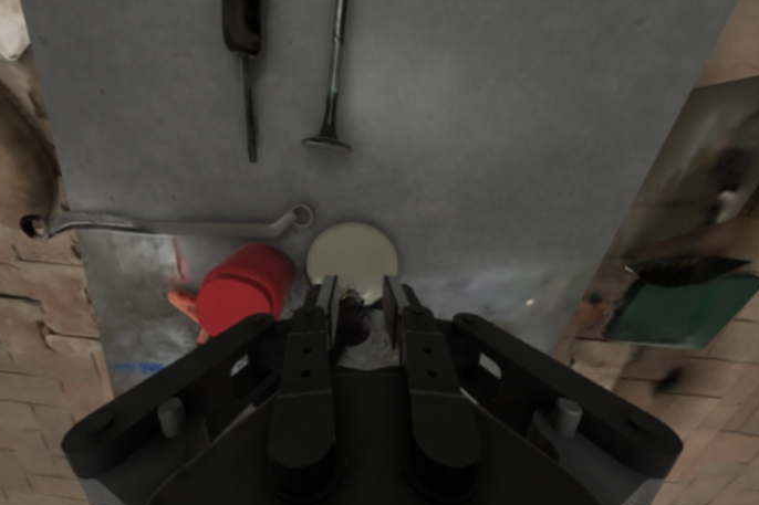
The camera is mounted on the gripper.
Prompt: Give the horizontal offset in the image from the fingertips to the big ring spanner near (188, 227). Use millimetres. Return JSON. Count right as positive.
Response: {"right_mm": -147}

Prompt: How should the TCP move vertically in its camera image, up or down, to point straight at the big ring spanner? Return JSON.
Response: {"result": "up"}

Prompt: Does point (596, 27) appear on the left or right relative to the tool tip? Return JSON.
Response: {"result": "right"}

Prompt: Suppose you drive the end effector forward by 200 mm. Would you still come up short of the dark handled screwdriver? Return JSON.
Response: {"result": false}

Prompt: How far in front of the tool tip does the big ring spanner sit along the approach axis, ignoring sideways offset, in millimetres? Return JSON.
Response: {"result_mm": 99}

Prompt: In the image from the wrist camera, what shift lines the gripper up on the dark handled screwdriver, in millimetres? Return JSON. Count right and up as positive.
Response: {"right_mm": -72, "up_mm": 157}

